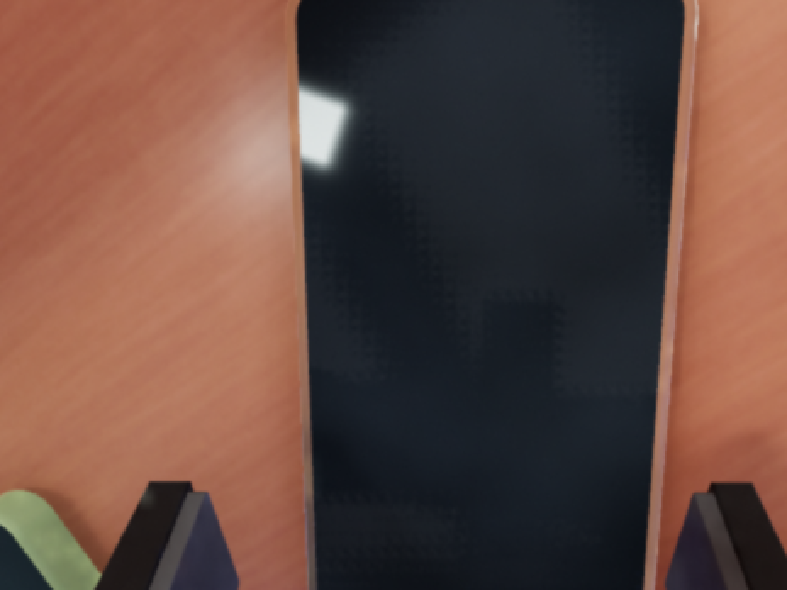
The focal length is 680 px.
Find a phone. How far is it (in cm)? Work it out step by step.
Pixel: (438, 528)
Opposite edges: (296, 333), (672, 333)
Span in the image = 672 - 296 = 376 px
Physical span: about 7.4 cm
Depth = focal length * physical span / span in the image = 680 * 7.4 / 376 = 13.4 cm
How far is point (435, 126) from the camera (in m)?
0.127
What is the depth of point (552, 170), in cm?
12.6
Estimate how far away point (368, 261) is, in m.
0.133
